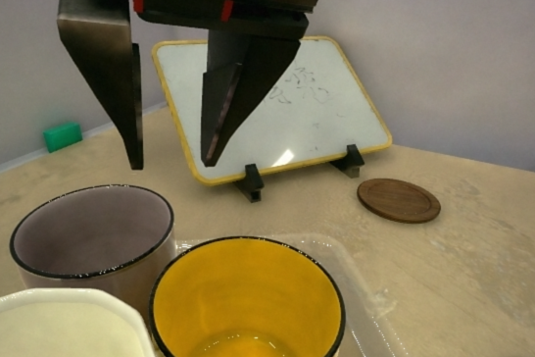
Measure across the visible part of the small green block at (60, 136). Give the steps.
Actual span ≈ 5.1 cm
Endpoints: (46, 142), (80, 130)
Span in pixels = √((80 - 46)² + (142 - 130)²) = 36 px
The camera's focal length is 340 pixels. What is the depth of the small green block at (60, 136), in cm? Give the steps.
Distance = focal length · actual span / span in pixels = 340 · 5.1 / 36 = 48.2 cm
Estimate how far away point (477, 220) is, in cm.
37.4
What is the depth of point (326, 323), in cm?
17.1
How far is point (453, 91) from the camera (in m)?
0.517
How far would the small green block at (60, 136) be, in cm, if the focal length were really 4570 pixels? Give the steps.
Distance = focal length · actual span / span in pixels = 4570 · 5.1 / 36 = 647.4 cm
